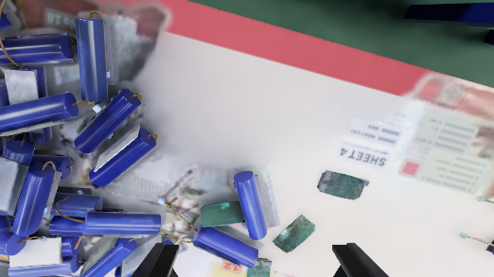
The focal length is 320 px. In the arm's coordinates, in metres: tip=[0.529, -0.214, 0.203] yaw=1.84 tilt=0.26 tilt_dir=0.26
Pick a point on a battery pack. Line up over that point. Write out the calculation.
Battery pack: at (5, 195)
Spot straight below the gripper: (248, 157)
Gap right in the picture ≈ -0.198 m
Gap up in the picture ≈ -0.013 m
Picture right, in the arm's axes = (cos(yaw), sin(yaw)) = (cos(1.84), sin(1.84)) = (-0.266, 0.964)
Picture up, in the arm's axes = (-sin(yaw), cos(yaw)) = (-0.964, -0.266)
Move = gap right × picture right + gap up × picture up = -0.198 × (-0.266, 0.964) + (-0.013) × (-0.964, -0.266) = (0.065, -0.187) m
New position = tip + move = (0.529, -0.214) + (0.065, -0.187) = (0.594, -0.401) m
Length of the move = √(0.065² + (-0.187)²) = 0.198 m
Lined up to begin with (within 0.02 m)? 0.198 ≥ 0.02, so no
